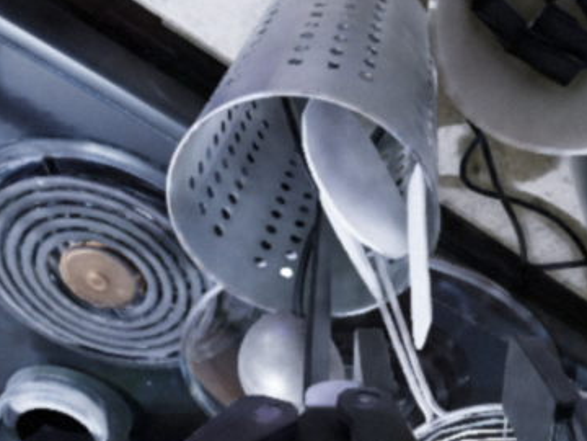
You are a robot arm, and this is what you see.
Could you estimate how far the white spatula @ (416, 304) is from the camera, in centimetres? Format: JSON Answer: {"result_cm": 24.1}
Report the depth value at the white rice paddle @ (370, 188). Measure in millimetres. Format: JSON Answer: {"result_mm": 295}
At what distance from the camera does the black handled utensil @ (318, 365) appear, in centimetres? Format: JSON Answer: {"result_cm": 25.4}
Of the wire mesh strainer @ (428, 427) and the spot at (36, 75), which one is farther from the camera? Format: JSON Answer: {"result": "spot at (36, 75)"}
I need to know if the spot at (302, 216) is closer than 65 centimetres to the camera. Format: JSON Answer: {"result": true}
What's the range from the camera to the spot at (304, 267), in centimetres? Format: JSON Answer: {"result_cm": 31.6}
